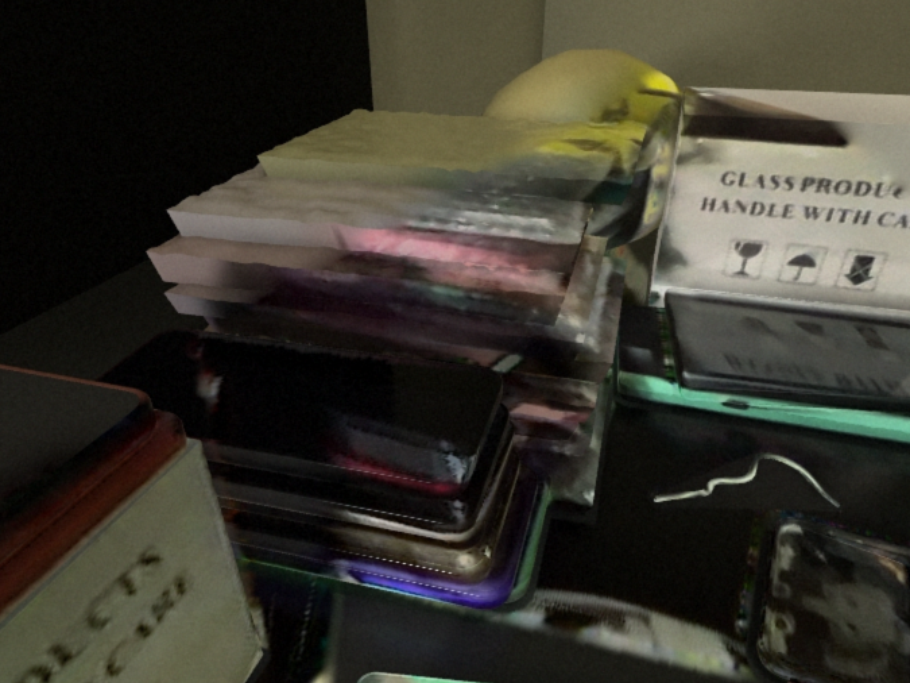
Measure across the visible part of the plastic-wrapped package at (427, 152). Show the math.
Real size ≈ 18.9 cm
Edge pixels: (280, 145), (636, 164)
Apparent size = √((636 - 280)² + (164 - 145)²) = 357 px
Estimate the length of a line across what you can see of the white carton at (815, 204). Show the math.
Real size ≈ 12.7 cm
Edge pixels: (811, 300), (820, 92)
Apparent size = √((820 - 811)² + (300 - 92)²) = 208 px
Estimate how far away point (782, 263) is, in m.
0.388
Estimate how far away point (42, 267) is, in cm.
42.6
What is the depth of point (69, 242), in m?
0.441
